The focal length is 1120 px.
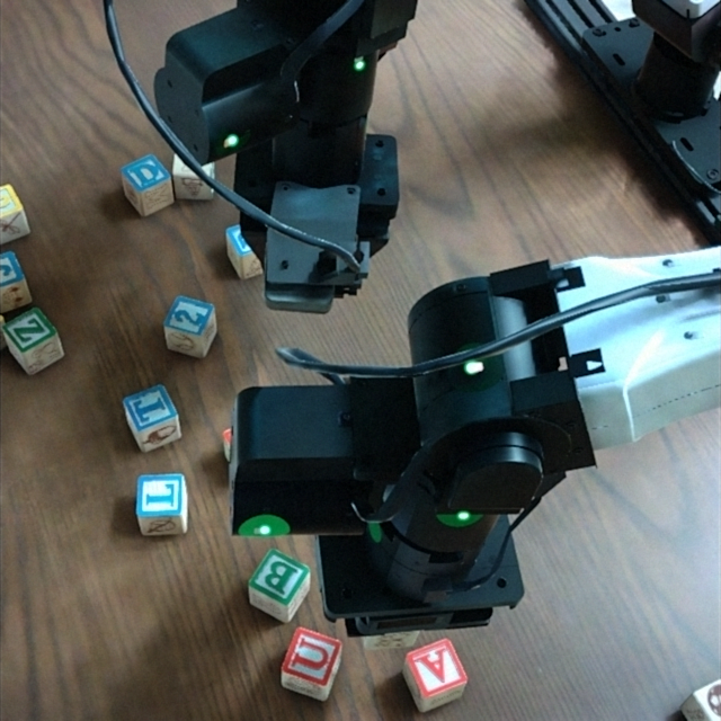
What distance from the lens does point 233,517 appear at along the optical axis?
47.2cm

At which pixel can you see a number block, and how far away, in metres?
(201,323), 0.827 metres

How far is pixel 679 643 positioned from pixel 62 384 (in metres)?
0.472

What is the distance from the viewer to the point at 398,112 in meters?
1.005

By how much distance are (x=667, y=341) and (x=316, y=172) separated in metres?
0.320

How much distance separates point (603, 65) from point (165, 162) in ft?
1.294

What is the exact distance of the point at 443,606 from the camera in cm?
55.8

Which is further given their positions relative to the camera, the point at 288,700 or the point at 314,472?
the point at 288,700

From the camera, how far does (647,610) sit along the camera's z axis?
75.0cm

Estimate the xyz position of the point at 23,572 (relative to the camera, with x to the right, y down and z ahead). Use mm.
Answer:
(-225, 141, 745)

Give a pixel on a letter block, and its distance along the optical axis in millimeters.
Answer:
(153, 187), 903 millimeters

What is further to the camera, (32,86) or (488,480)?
(32,86)

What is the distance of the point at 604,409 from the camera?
1.351 feet

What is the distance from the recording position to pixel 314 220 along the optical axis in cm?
66.5

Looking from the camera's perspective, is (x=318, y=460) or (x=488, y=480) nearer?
(x=488, y=480)

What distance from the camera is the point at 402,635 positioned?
2.115 ft

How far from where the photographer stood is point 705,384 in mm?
416

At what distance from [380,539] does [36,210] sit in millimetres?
520

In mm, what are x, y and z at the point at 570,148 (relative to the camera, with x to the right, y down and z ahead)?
(186, -188, 990)
